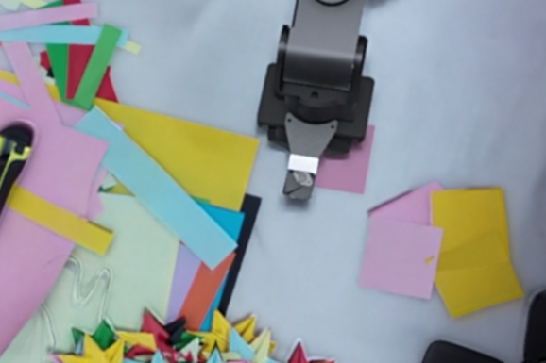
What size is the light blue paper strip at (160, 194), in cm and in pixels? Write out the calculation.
Real size ≈ 21.1 cm
Edges: (82, 118), (225, 256)
Size in pixels = √((225 − 82)² + (256 − 118)²) = 199 px
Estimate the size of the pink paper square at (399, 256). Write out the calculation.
Real size ≈ 7.1 cm
Edges: (364, 250), (436, 264)
Size in pixels = √((436 − 364)² + (264 − 250)²) = 73 px
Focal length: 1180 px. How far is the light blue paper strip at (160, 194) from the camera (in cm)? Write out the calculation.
Depth = focal length × real size ÷ size in pixels = 1180 × 21.1 ÷ 199 = 125.1 cm
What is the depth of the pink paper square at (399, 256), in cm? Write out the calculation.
Depth = focal length × real size ÷ size in pixels = 1180 × 7.1 ÷ 73 = 114.8 cm
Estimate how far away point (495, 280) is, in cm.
117.4
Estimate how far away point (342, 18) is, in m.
1.001
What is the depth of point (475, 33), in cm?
120.1
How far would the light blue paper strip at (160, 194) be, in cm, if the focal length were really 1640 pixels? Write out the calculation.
Depth = focal length × real size ÷ size in pixels = 1640 × 21.1 ÷ 199 = 173.9 cm
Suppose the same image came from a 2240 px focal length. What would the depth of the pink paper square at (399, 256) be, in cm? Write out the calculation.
Depth = focal length × real size ÷ size in pixels = 2240 × 7.1 ÷ 73 = 217.9 cm
